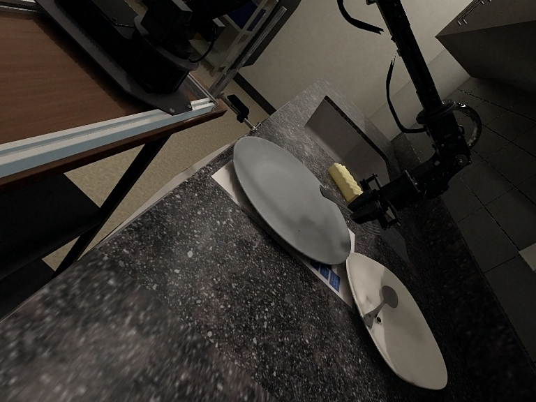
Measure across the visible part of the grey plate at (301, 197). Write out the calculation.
True span ≈ 25.9 cm
Edges: (238, 140), (345, 260)
Span in the image = √((345 - 238)² + (260 - 140)²) = 161 px
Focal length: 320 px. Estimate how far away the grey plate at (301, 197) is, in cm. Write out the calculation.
Distance from the camera = focal length × true span / span in the image = 320 × 25.9 / 161 = 51.5 cm
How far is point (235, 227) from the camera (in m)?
0.40
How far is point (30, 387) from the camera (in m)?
0.18
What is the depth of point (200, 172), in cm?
42.4
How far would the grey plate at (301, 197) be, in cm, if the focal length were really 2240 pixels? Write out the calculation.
Distance from the camera = focal length × true span / span in the image = 2240 × 25.9 / 161 = 360.3 cm
